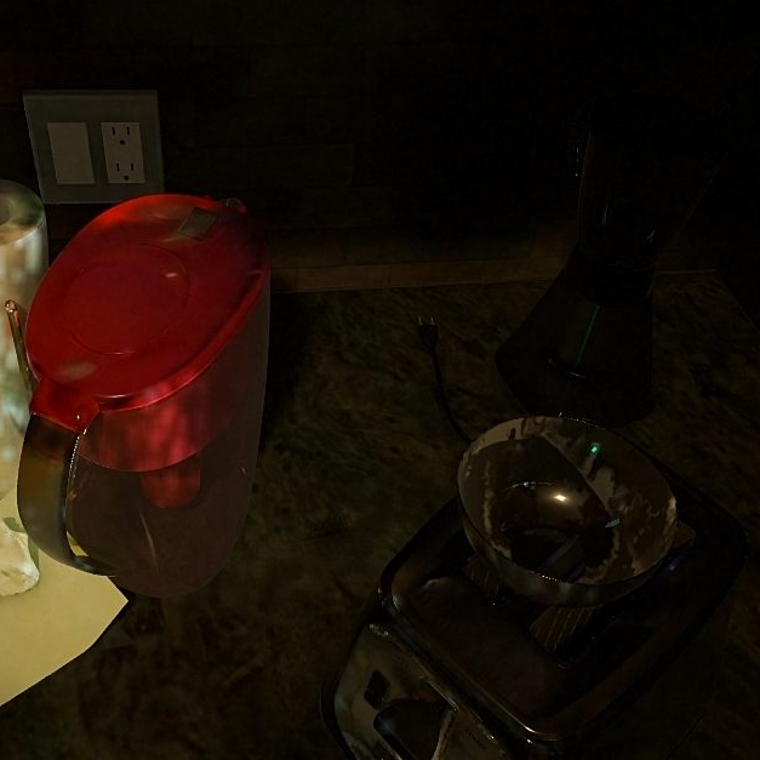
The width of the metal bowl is 121 millimeters.
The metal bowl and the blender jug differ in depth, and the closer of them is the metal bowl.
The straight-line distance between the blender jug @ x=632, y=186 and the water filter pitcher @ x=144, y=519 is 439 millimeters.
